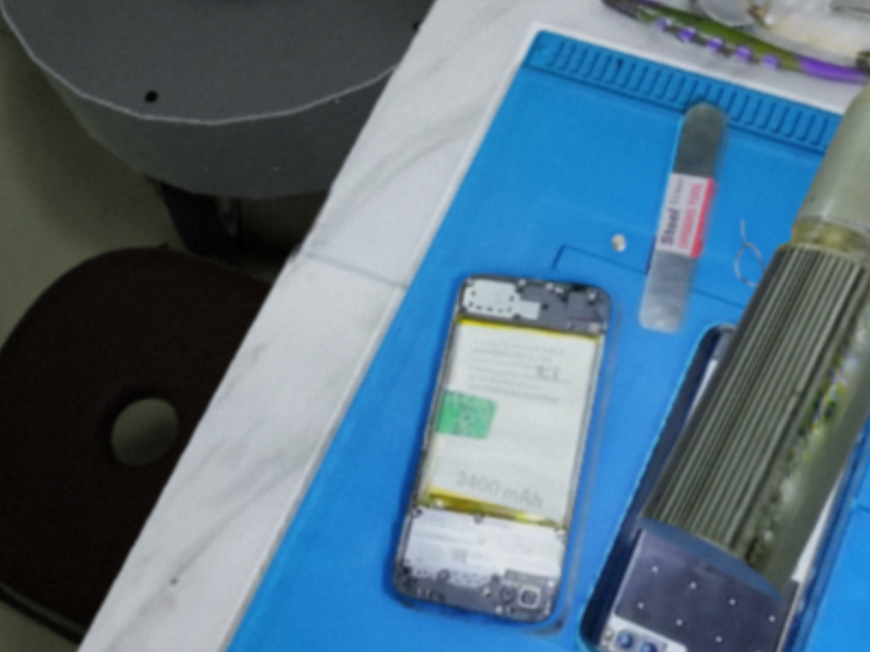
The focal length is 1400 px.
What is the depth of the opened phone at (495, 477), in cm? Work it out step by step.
True size ≈ 15.3 cm
Endpoints: (469, 612), (536, 278)
Size in the image = sqrt((536 - 469)^2 + (612 - 278)^2) = 341 px
Depth = focal length * true size / size in the image = 1400 * 15.3 / 341 = 62.8 cm
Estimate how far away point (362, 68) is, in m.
1.222
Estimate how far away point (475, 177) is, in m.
0.684
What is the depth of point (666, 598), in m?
0.576
